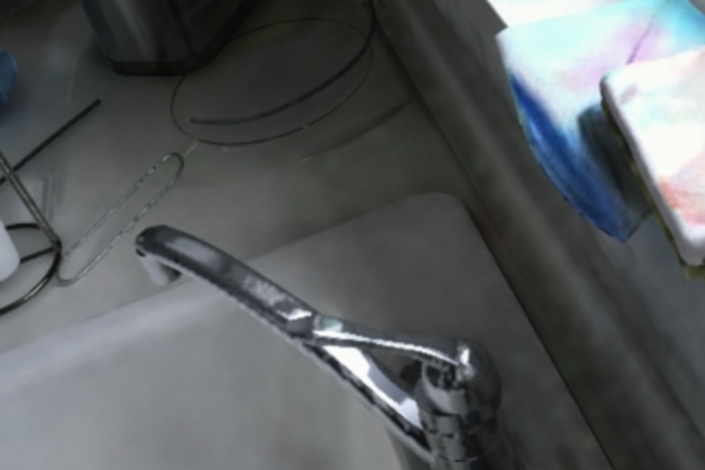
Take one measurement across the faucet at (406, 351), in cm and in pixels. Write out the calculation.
Real span: about 10.7 cm
Opposite edges: (337, 317), (502, 398)
Span in pixels = sqrt((502 - 337)^2 + (398 - 317)^2) = 184 px
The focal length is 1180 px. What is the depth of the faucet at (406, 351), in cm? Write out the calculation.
Depth = focal length * real span / span in pixels = 1180 * 10.7 / 184 = 68.6 cm
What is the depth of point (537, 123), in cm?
59.4
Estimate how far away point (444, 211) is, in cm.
95.1
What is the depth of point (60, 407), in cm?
97.7
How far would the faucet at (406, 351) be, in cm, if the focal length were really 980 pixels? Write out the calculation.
Depth = focal length * real span / span in pixels = 980 * 10.7 / 184 = 57.0 cm
